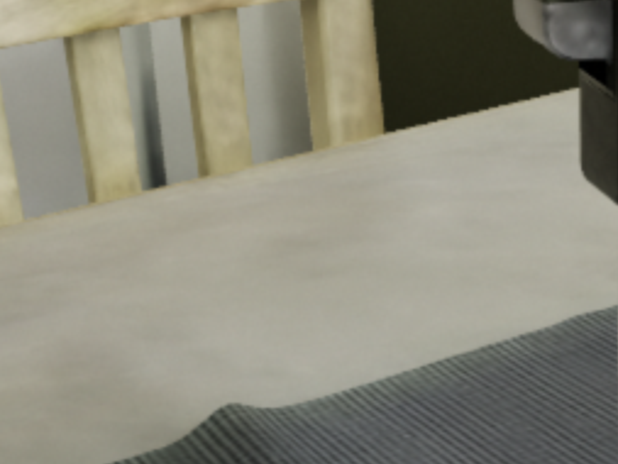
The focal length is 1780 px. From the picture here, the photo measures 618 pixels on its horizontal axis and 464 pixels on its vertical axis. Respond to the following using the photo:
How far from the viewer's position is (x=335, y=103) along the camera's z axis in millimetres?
909

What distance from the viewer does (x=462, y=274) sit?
643 mm

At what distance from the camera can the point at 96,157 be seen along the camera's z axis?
2.879 ft

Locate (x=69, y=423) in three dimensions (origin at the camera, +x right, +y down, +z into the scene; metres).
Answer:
(-0.074, 0.059, 0.556)

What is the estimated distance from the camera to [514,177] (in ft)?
2.42

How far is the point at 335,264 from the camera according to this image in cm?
66.2

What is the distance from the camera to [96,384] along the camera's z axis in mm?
581

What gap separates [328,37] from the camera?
90.6 centimetres

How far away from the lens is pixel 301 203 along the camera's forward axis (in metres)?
0.73

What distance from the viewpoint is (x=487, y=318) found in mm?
605

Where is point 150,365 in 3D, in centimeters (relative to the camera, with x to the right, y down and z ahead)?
(-5.3, 4.4, 59.2)
